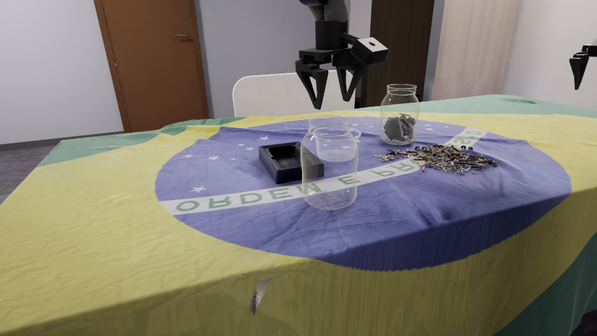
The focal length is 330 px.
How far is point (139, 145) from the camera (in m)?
0.99
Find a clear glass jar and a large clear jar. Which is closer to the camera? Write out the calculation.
Clear glass jar: at (320, 143), depth ≈ 55.9 cm
Large clear jar: at (399, 121), depth ≈ 89.7 cm
Depths: 55.9 < 89.7
Closer to the camera: clear glass jar
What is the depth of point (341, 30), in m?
0.54
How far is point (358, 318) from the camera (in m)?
0.56
